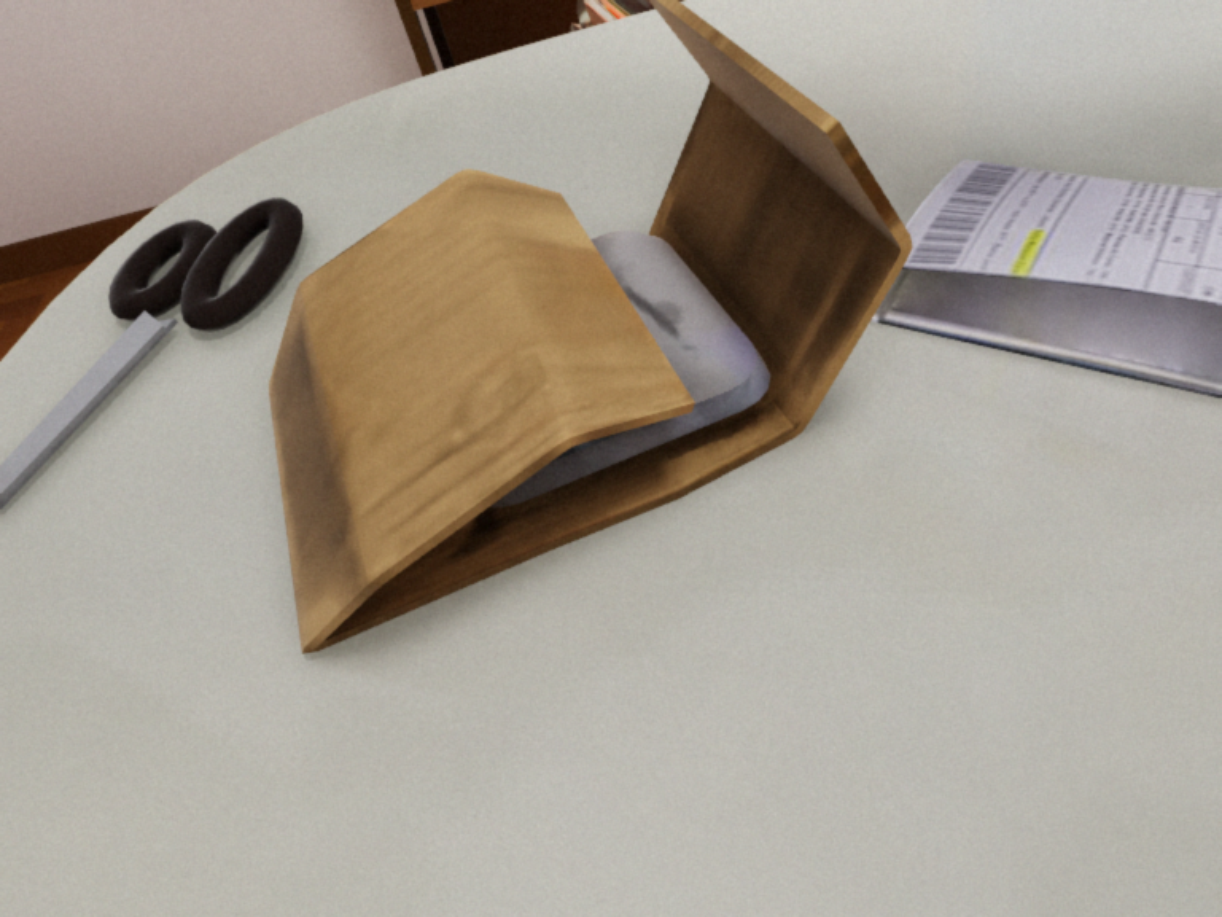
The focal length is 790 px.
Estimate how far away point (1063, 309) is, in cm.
21.9
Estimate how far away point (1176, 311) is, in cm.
21.1
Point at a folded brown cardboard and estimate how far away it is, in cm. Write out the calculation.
Pixel: (379, 479)
Opposite edges: (291, 566), (840, 124)
Apparent size = sqrt((840 - 291)^2 + (566 - 124)^2) = 705 px
True size ≈ 16.4 cm
Depth = focal length * true size / apparent size = 790 * 16.4 / 705 = 18.4 cm
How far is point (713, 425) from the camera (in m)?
0.216
